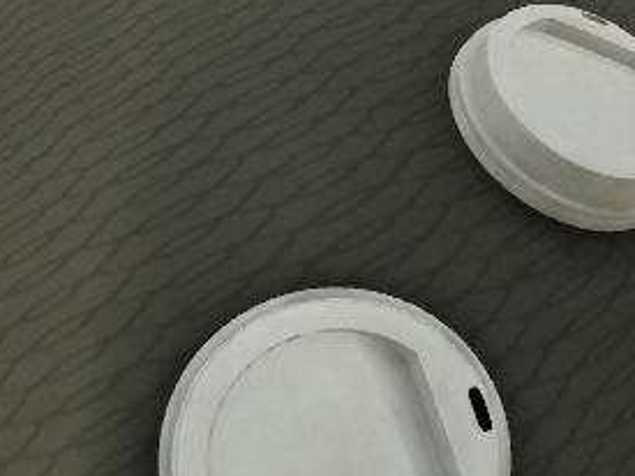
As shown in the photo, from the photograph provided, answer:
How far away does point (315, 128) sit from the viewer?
17.3 centimetres

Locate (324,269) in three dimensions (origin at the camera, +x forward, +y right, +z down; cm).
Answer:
(15.3, 0.2, 0.9)

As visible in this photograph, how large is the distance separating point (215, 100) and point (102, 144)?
40 millimetres

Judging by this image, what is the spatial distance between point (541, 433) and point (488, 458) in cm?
3.1

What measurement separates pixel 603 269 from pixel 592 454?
5.7 cm

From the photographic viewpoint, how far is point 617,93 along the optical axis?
0.16 meters

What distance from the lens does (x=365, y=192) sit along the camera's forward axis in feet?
0.54

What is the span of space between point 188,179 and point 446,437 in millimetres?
106

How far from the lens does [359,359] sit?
0.12 m

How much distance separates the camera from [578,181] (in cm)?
15.2

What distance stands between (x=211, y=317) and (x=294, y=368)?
34 millimetres

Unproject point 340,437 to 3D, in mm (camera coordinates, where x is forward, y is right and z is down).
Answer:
(117, 5, 45)

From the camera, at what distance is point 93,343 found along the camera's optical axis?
143 mm

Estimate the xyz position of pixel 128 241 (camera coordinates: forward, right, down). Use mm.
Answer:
(156, -56, 0)

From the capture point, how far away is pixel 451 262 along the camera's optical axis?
6.09 inches

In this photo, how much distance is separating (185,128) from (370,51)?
7.0cm

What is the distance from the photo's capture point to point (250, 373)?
123mm

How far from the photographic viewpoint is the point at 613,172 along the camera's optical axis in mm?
147
